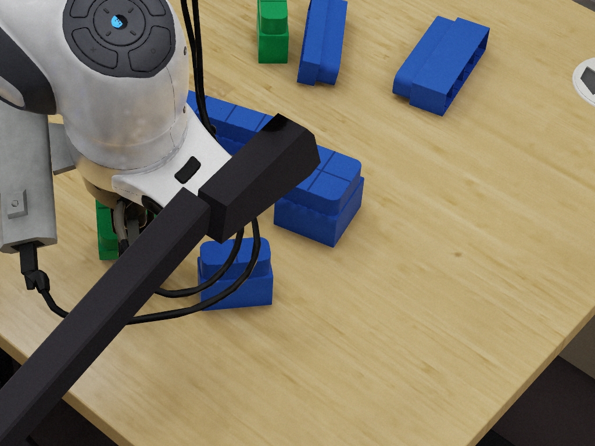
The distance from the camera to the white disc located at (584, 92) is 4.3 feet.
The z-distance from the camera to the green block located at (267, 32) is 4.2 feet.
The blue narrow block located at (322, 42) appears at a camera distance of 4.2 feet.
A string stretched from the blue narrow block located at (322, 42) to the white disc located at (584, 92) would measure 0.9 feet.
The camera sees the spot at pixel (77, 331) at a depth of 2.0 feet.
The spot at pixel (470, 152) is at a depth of 4.0 feet.
